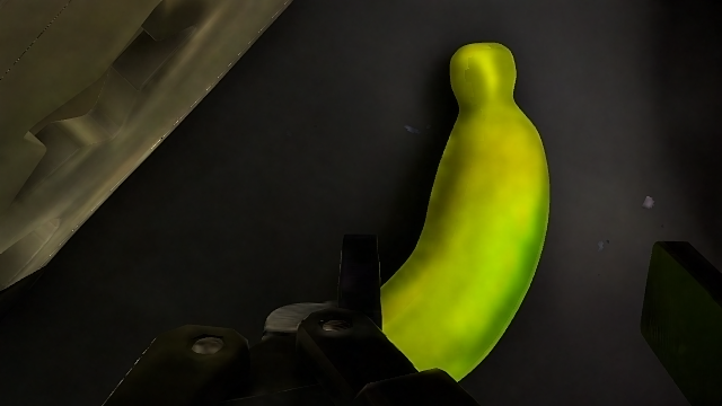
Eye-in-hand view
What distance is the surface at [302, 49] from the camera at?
20.2 cm

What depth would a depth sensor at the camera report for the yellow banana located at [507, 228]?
17.6 cm

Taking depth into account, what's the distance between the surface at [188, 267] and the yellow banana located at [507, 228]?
8.1 cm

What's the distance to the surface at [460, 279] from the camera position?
17.7 cm

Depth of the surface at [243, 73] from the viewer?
20.3 cm

